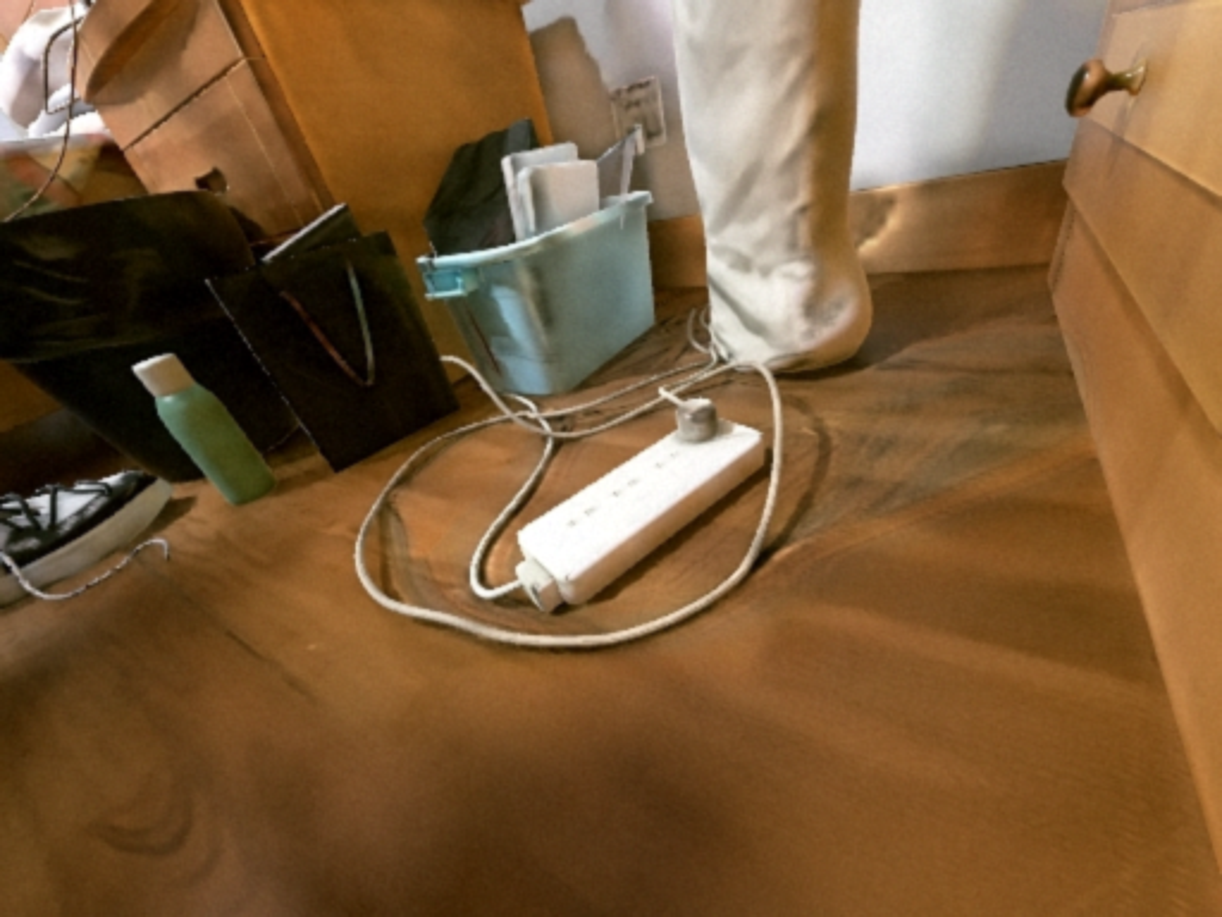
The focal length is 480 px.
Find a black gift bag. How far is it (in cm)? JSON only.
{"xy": [347, 330], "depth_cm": 50.5}
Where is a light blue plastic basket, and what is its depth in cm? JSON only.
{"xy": [593, 299], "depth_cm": 58.6}
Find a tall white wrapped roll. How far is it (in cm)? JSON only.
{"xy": [772, 206], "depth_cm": 41.2}
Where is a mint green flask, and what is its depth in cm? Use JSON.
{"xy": [194, 411], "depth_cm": 47.2}
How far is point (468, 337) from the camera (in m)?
0.59
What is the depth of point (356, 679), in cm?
29.5
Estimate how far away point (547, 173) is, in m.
0.49
